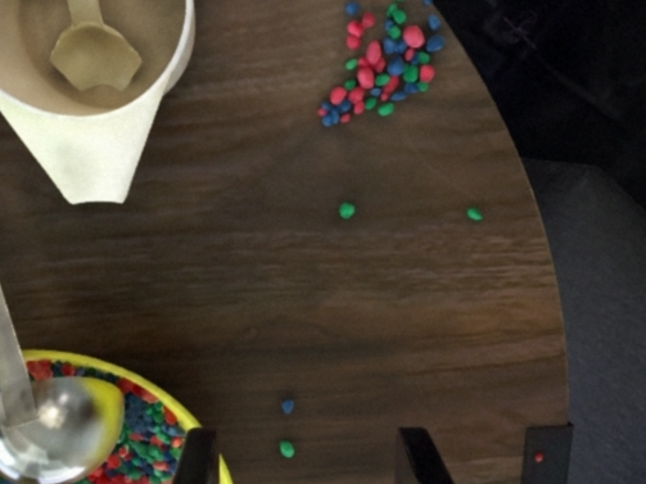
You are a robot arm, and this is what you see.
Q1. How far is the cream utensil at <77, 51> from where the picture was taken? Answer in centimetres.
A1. 30.4

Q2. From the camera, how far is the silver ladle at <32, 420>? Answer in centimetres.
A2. 26.7

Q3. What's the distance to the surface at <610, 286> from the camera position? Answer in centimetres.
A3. 119.1

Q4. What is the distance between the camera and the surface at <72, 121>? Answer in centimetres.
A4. 23.6

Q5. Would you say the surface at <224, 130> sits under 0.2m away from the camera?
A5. no

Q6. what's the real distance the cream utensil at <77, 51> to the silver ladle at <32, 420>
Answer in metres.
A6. 0.159

